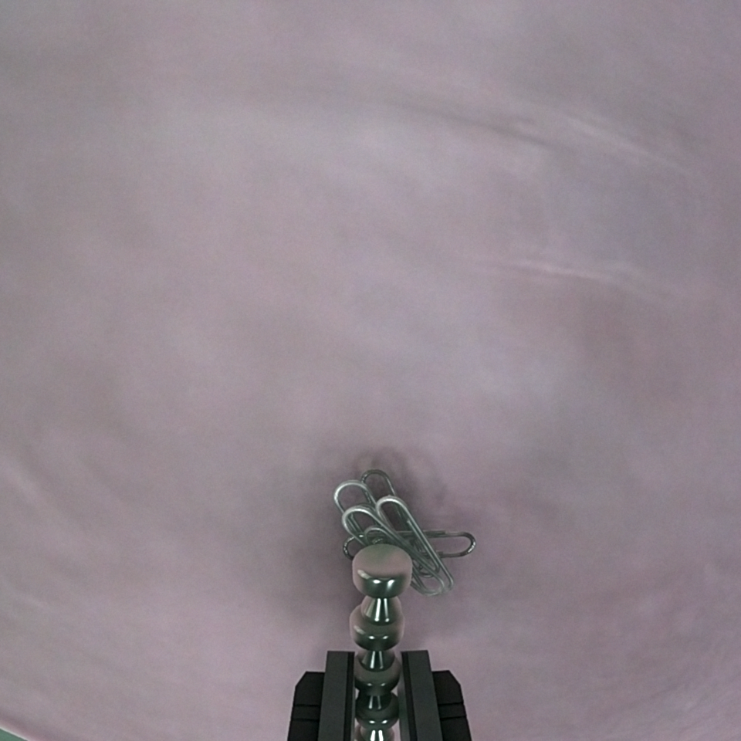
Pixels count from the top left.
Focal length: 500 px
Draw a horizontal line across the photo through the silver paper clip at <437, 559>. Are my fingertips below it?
yes

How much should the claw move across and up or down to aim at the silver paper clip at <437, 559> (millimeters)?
12 millimetres to the right; 38 millimetres up

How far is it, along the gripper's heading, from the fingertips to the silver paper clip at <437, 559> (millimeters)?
around 7 millimetres

